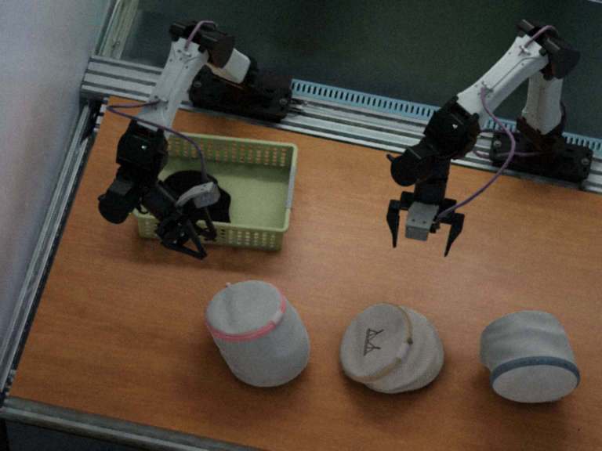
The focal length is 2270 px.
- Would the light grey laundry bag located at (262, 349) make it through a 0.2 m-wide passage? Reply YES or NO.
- YES
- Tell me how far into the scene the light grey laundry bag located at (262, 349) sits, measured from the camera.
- 4.12 m
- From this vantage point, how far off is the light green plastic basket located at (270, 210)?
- 4.42 m
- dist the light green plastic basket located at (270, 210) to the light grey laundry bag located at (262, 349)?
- 0.39 m
